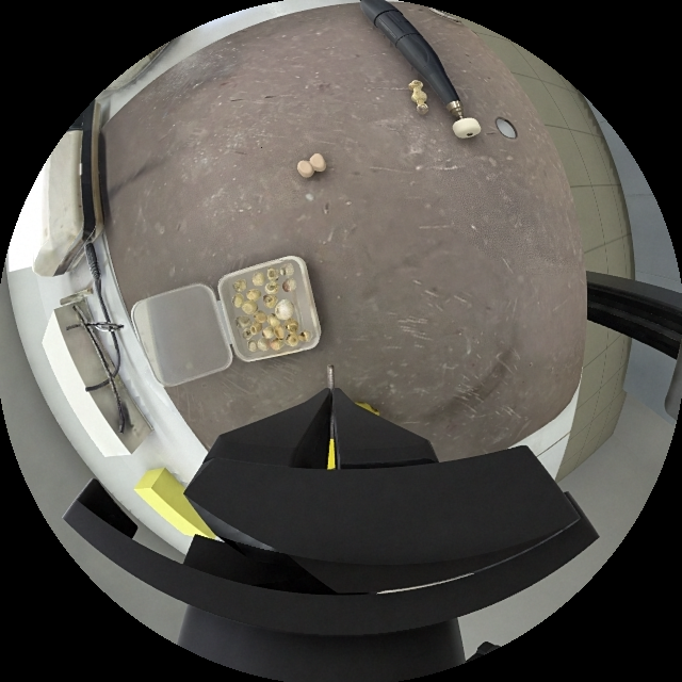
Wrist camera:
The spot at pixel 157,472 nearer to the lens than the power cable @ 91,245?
No.
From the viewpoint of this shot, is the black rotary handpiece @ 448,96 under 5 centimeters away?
No.
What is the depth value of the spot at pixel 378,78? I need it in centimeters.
9.7 centimeters.
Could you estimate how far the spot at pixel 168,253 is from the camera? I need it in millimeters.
139 millimeters.
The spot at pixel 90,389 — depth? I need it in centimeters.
13.2 centimeters.
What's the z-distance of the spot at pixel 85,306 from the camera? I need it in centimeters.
14.7 centimeters.
